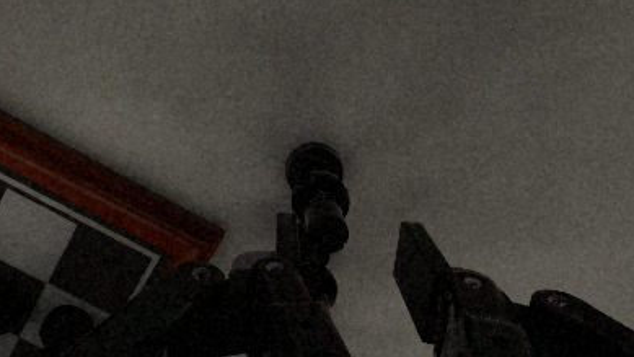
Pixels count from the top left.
* **finger-to-point at [471, 183] gap:** 12 cm
